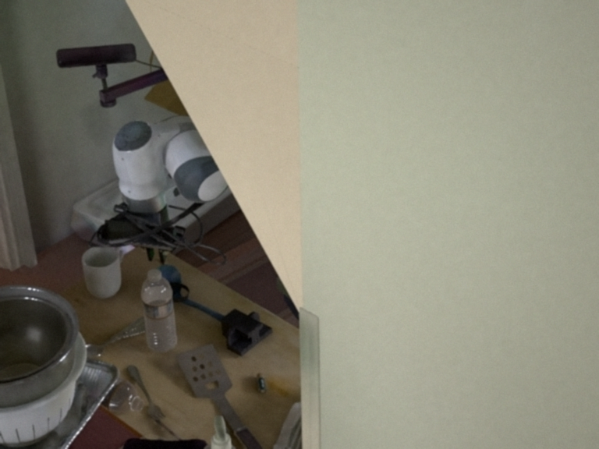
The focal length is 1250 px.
From the camera, how far is the white cup located at x=95, y=259 (feet)? Reply in plain English.
=> Somewhere near 9.3 feet.
How much distance separates the camera from point x=332, y=129 (feet)? Reply in plain English.
=> I'd estimate 3.9 feet.
Could you estimate how far the clear plastic water bottle located at x=158, y=334 is from the camera (feet)? Reply in plain English.
=> It's roughly 8.7 feet from the lens.
Find the distance between the silver metal bowl located at x=15, y=397 and the camera. Give it in feet. Reply in plain English.
=> Roughly 6.9 feet from the viewpoint.
what is distance of the slotted metal spatula located at x=249, y=443 to the camera
Give it in feet. Reply in plain English.
=> I'd estimate 8.0 feet.
In this picture, how far from the camera is the white plastic colander located at x=25, y=429 (feet)? Reply in plain English.
=> Its depth is about 7.1 feet.
Is point x=481, y=376 located more distant from the camera compared to point x=157, y=129?
=> No.
How far is point x=30, y=109 from where the picture was taken (feet)? Reply in plain English.
=> Point x=30, y=109 sits about 13.7 feet away.
